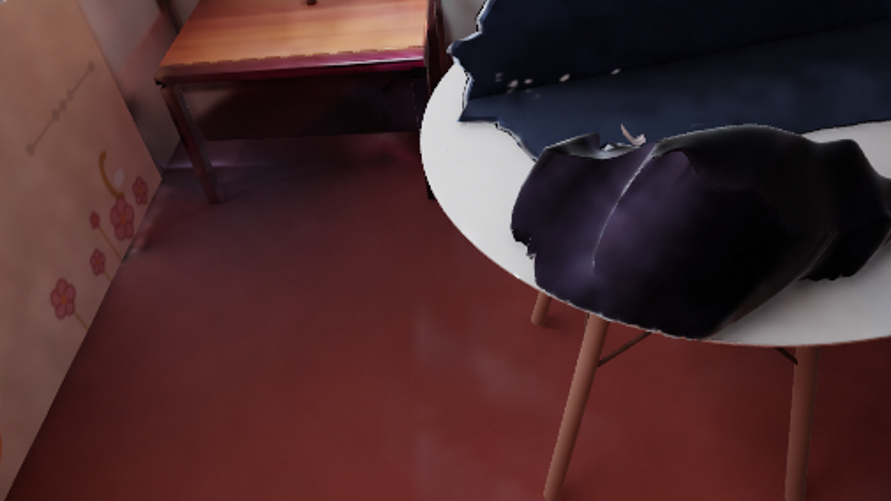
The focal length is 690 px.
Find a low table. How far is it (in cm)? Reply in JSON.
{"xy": [212, 83], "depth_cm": 190.4}
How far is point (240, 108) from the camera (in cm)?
195.2
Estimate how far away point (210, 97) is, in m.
1.938
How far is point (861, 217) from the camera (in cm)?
71.6
